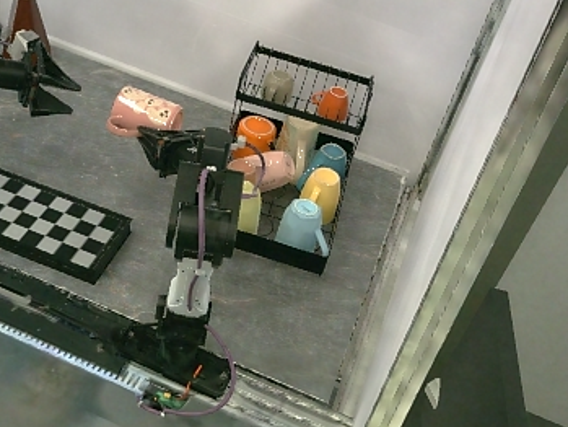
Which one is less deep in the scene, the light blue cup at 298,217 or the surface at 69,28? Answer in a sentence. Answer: Of the light blue cup at 298,217 and the surface at 69,28, nearest the camera position is the light blue cup at 298,217.
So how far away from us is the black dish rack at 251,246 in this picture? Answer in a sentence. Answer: From the viewpoint of this photo, the black dish rack at 251,246 is 150 centimeters away.
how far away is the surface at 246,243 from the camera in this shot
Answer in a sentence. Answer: The surface at 246,243 lies at roughly 150 centimeters from the camera.
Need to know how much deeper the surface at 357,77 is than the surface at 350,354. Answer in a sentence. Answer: The additional distance from the camera to the surface at 357,77, beyond the surface at 350,354, is 22 centimeters.
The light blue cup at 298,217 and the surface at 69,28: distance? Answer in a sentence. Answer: Between the light blue cup at 298,217 and the surface at 69,28, the distance is 92 centimeters.
